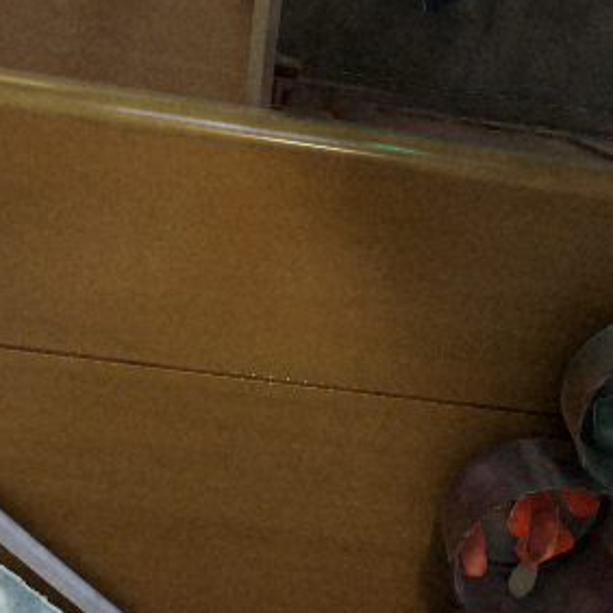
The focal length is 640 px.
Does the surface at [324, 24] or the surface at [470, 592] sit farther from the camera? The surface at [324, 24]
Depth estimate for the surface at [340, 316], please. About 22.0 centimeters
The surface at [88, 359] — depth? About 22.8 centimeters
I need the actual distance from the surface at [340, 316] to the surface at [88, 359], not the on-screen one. About 9.0 centimeters
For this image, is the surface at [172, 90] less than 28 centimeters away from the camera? No
